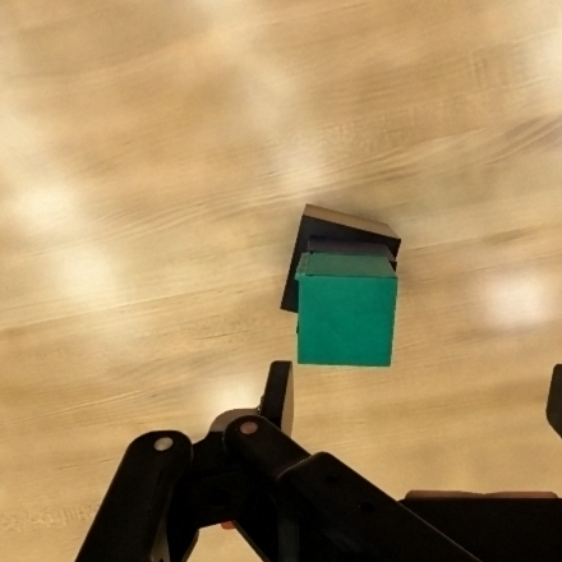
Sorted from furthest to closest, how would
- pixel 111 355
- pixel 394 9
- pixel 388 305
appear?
pixel 111 355 → pixel 394 9 → pixel 388 305

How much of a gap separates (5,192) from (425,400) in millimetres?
385

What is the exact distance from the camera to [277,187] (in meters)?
0.36

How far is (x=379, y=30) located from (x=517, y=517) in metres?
0.33

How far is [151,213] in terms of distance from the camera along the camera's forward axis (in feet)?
1.22

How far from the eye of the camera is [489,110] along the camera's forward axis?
32.5 centimetres

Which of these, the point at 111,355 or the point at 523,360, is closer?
the point at 523,360

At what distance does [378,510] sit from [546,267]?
341 mm

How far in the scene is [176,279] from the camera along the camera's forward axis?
384mm

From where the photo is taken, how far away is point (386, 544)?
0.224 ft

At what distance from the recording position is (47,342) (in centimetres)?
41.2

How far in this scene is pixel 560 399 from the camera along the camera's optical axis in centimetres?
13.8

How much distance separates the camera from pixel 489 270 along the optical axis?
1.165 ft

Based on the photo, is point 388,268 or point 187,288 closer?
point 388,268

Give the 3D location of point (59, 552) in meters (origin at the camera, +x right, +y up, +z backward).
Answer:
(-0.225, -0.279, -0.476)

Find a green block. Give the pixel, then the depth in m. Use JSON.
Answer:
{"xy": [334, 334], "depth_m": 0.210}

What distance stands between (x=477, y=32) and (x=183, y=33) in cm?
20.5

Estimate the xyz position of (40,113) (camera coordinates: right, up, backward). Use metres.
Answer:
(-0.177, 0.124, -0.360)
